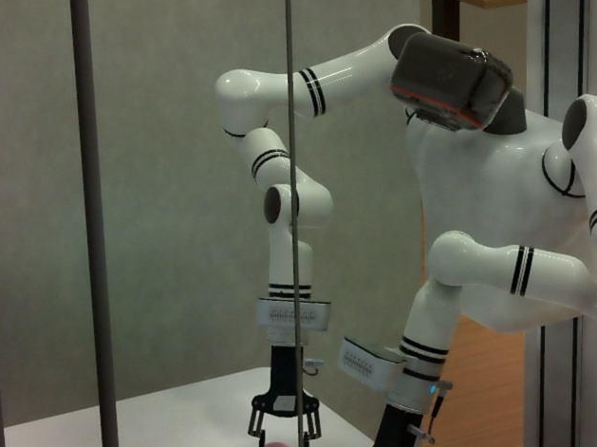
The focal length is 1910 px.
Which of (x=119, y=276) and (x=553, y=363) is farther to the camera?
(x=119, y=276)

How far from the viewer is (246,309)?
3581mm

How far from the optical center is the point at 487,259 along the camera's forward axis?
86.97 inches

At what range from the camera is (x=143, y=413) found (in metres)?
2.970

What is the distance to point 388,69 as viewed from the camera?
273.4 cm

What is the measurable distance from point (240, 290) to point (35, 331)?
1.332 feet

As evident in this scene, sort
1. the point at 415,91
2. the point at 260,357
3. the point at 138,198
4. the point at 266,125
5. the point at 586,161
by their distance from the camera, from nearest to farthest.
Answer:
the point at 586,161
the point at 415,91
the point at 266,125
the point at 138,198
the point at 260,357

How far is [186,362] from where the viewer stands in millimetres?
3551

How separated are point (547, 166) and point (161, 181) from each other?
1.119 m

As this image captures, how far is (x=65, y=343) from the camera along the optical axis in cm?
341.9

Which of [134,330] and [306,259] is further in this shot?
[134,330]

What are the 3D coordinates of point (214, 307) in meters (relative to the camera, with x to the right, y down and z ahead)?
(-0.155, 0.155, 3.547)

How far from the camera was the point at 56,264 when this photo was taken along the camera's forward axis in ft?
11.045

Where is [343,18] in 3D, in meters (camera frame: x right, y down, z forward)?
(0.082, -0.375, 3.501)

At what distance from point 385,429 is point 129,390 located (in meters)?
1.298

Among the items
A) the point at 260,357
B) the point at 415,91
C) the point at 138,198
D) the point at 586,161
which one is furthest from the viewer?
the point at 260,357

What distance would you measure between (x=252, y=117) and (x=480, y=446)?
1.981 m

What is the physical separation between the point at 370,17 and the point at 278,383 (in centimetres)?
113.5

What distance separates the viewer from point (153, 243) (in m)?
3.447

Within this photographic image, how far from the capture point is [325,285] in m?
3.650

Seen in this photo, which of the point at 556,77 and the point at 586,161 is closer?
the point at 586,161

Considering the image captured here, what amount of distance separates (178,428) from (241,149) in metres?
0.492

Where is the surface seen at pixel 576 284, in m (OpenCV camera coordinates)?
(0.322, 0.070, 2.216)
